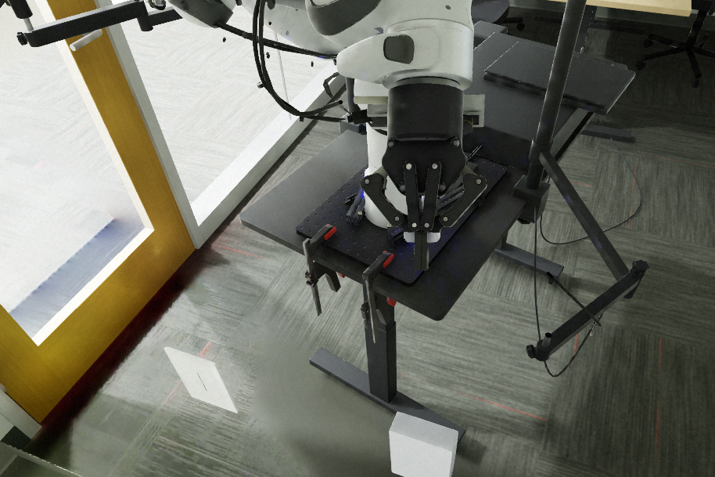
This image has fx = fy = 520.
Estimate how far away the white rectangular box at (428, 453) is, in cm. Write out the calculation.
Physical size ≈ 8.1 cm
Endpoints: (389, 440), (454, 462)
Size in the image = √((454 - 389)² + (462 - 440)²) = 69 px
Distance from the camera = focal length · physical size / size in the image = 520 · 8.1 / 69 = 61.0 cm
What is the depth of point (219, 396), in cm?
70.5
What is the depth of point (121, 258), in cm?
201.4
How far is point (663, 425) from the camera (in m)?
1.789
